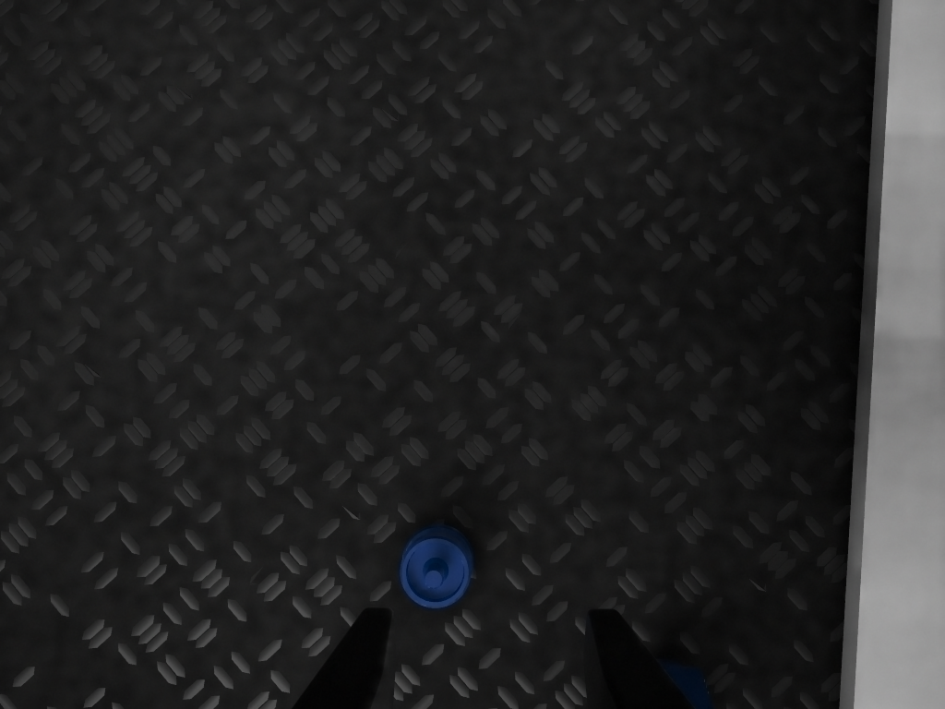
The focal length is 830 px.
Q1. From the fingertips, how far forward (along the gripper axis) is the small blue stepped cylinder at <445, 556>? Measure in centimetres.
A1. The small blue stepped cylinder at <445, 556> is 3.7 centimetres ahead.

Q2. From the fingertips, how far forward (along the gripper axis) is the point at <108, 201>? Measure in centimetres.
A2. The point at <108, 201> is 8.6 centimetres ahead.

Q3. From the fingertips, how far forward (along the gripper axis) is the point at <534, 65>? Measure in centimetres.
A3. The point at <534, 65> is 10.3 centimetres ahead.

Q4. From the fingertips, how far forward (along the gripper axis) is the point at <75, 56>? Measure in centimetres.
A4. The point at <75, 56> is 10.3 centimetres ahead.

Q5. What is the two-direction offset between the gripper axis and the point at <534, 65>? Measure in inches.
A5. Aligning the claw with the point at <534, 65> in gripper coordinates takes 0.4 inches right and 2.5 inches up.

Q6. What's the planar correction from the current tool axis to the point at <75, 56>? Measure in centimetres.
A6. To line the gripper up with the point at <75, 56> in its own frame, it should move 8.9 centimetres left and 6.6 centimetres up.

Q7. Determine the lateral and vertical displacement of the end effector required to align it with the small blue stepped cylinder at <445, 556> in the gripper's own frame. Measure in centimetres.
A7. To line the gripper up with the small blue stepped cylinder at <445, 556> in its own frame, it should move 0.8 centimetres left and 1.7 centimetres down.

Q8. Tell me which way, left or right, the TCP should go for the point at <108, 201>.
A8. Looks like left.

